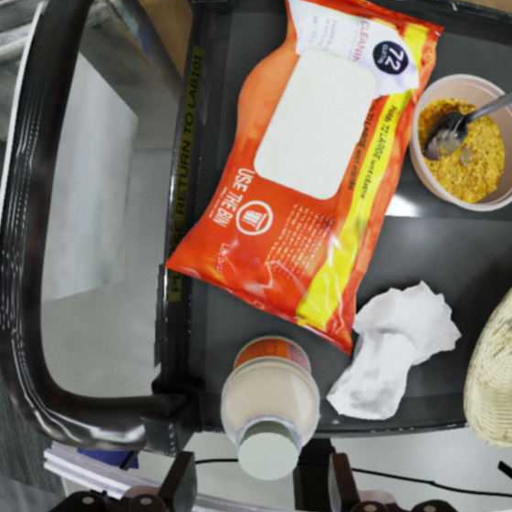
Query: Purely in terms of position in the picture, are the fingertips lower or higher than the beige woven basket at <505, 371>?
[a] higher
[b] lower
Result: b
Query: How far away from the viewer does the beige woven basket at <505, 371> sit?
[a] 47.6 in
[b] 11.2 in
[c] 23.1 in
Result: b
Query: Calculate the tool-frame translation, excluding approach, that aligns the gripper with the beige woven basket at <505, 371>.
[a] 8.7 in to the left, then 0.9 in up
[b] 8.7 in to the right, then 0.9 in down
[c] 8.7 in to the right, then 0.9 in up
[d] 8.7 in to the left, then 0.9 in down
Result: b
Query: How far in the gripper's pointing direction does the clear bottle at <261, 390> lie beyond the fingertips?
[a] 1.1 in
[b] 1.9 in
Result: b
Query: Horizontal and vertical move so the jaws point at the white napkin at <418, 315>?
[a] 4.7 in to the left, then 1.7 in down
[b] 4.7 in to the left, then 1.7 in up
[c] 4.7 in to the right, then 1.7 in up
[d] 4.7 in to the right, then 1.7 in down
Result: c
